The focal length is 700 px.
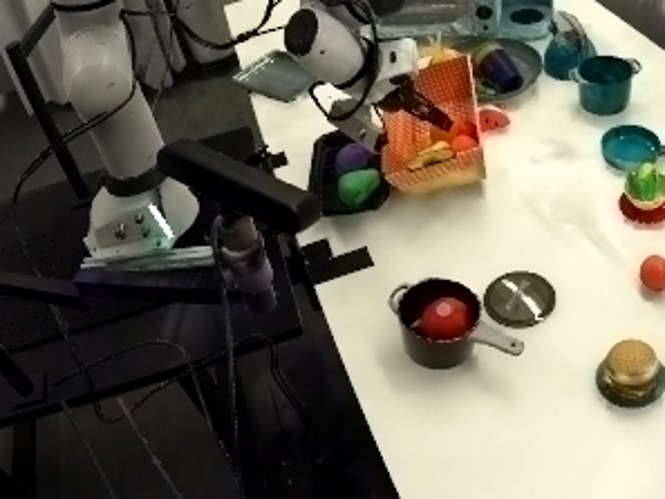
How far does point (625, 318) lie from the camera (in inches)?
37.98

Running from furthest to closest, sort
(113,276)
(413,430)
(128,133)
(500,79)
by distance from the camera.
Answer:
(500,79) > (128,133) > (413,430) > (113,276)

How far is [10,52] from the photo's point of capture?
1211 mm

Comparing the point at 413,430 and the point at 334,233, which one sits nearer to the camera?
the point at 413,430

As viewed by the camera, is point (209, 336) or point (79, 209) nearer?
point (209, 336)

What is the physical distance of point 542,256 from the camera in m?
1.09

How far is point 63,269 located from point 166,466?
78.5 centimetres

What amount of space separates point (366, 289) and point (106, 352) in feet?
1.51

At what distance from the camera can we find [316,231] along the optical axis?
1.25 m

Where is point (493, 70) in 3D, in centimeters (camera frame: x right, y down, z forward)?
(33.1, -37.1, 138.9)

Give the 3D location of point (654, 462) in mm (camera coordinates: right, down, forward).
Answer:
(396, 285, 802)

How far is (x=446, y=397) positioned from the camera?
95.6cm

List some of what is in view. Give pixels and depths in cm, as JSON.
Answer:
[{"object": "black saucepan", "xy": [451, 354], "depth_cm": 94.5}, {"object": "round pot lid", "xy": [502, 305], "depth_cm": 102.9}, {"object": "teal pot", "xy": [594, 74], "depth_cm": 133.6}, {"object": "teal frying pan", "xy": [619, 144], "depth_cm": 122.6}]

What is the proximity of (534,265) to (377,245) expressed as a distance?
270 millimetres

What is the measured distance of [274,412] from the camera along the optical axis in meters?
1.92

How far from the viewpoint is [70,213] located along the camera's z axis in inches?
57.43

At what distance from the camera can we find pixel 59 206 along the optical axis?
1486mm

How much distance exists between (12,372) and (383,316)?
618mm
